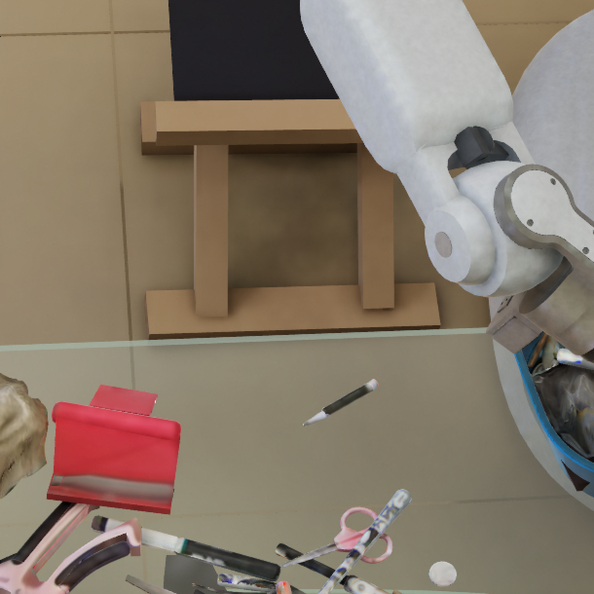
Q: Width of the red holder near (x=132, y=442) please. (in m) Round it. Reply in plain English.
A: The estimated width of the red holder near (x=132, y=442) is 0.1 metres.
